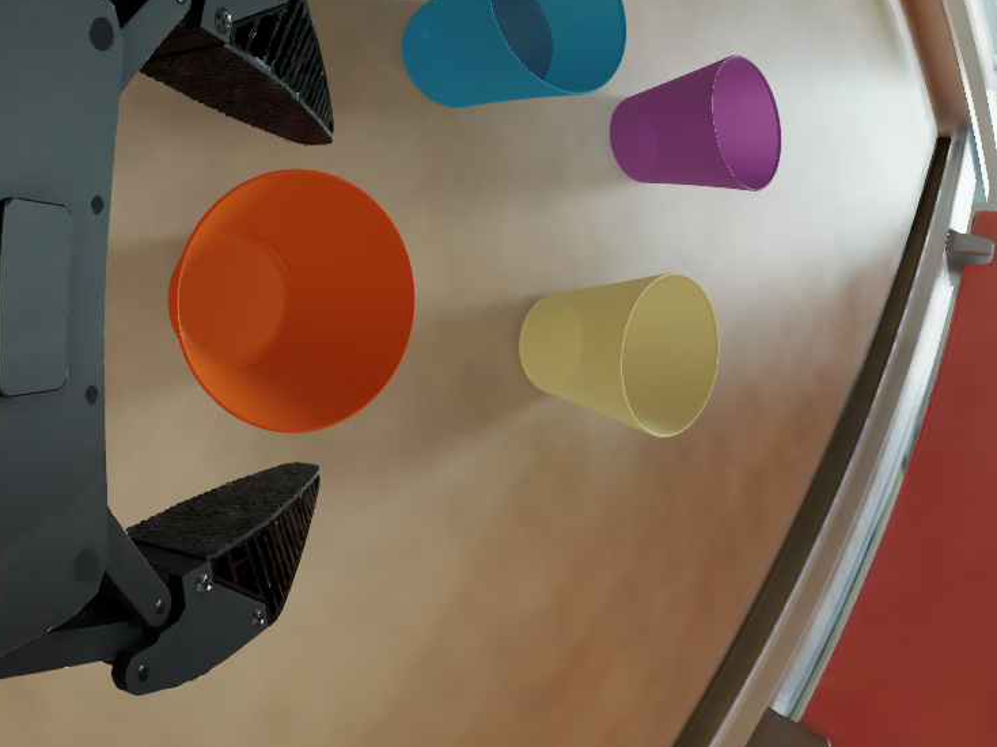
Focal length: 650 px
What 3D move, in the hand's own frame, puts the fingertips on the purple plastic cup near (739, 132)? For the tool tip to get to the purple plastic cup near (739, 132), move it 161 mm to the right, 113 mm up and 214 mm forward.
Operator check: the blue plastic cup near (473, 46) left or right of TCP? To grasp the blue plastic cup near (473, 46), the jaws have to slide right.
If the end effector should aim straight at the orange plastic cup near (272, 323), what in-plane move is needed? The alignment correction needed for the orange plastic cup near (272, 323) in the tool frame is 56 mm to the left and 6 mm down.
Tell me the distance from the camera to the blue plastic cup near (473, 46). The range from the camera to the blue plastic cup near (473, 46) is 235 mm.
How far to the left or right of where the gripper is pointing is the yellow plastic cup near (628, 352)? The horizontal offset in the image from the tool tip to the yellow plastic cup near (628, 352) is 89 mm to the right.
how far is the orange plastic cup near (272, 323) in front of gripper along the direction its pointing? Along the gripper's pointing direction, the orange plastic cup near (272, 323) lies ahead of the fingertips by 52 mm.
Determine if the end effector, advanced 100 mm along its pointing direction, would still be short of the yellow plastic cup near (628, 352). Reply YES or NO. YES
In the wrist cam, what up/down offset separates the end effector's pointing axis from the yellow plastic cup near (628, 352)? For the arm to point straight at the yellow plastic cup near (628, 352), its up/down shift in the gripper's own frame is 24 mm down.
